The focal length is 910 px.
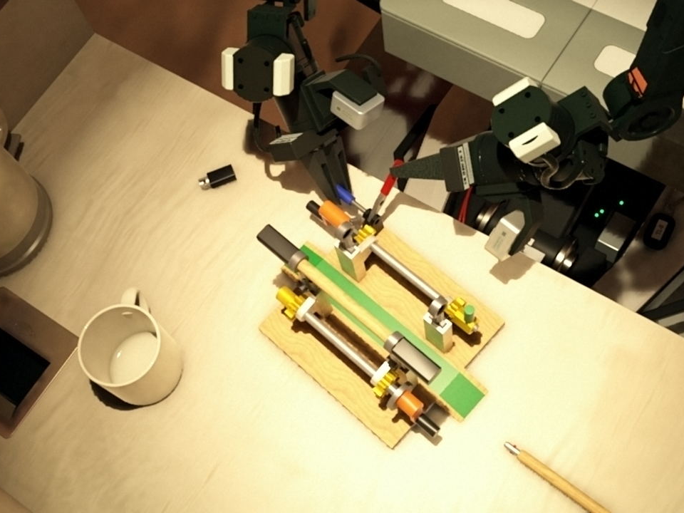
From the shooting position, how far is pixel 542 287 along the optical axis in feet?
3.274

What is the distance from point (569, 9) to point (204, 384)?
24.79 inches

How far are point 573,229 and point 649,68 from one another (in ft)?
3.044

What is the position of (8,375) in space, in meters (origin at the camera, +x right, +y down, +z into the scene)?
(-0.409, 0.146, 1.100)

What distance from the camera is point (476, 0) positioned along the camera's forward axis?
114.4 cm

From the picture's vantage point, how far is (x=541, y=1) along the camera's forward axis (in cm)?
113.1

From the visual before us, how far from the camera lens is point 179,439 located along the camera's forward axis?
982 millimetres

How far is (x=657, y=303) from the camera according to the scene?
1.589 meters

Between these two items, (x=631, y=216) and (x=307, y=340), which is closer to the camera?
(x=307, y=340)

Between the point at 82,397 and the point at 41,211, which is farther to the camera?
the point at 41,211

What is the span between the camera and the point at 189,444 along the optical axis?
3.210 feet

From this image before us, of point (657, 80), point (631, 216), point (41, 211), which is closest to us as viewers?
point (657, 80)

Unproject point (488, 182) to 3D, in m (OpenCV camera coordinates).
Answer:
(0.144, -0.073, 0.900)

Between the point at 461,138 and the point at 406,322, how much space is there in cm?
73.7

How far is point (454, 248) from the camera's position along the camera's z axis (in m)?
1.028

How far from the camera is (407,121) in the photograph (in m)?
1.962

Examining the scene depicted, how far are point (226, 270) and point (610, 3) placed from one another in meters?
0.567
